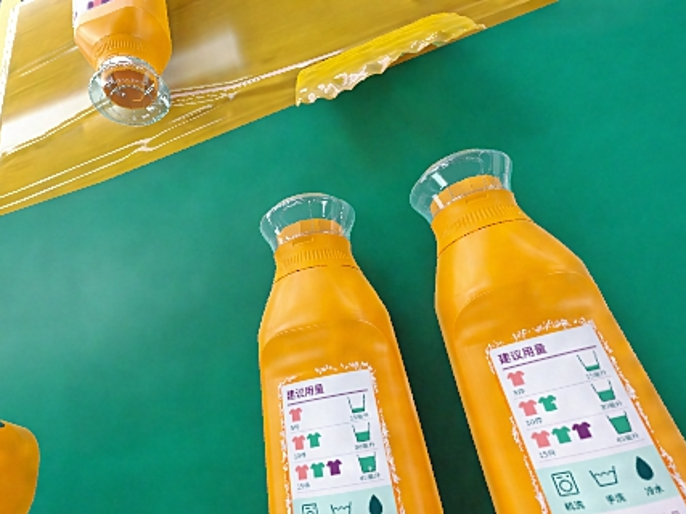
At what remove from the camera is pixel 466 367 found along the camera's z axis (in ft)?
0.67

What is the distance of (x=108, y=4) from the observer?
34.3cm

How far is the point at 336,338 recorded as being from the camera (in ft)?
0.69

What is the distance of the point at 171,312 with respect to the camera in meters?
0.31

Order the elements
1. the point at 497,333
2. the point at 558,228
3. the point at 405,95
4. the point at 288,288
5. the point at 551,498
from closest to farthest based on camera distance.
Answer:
the point at 551,498, the point at 497,333, the point at 288,288, the point at 558,228, the point at 405,95

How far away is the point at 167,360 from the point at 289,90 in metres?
0.25

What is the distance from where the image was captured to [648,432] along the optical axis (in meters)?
0.17

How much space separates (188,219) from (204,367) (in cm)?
12.4

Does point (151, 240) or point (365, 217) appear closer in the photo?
point (365, 217)

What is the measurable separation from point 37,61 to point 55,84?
0.06 metres

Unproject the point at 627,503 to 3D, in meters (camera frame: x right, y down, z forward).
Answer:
(0.110, 0.095, 0.164)

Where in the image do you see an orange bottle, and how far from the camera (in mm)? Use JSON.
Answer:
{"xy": [314, 349], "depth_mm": 211}

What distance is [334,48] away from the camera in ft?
1.19

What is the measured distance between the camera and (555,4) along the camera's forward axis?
0.34 meters

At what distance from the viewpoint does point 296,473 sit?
19.4cm

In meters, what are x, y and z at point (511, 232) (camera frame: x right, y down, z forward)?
(0.085, -0.013, 0.211)

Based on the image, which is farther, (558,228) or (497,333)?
(558,228)

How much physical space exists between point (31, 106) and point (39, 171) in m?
0.10
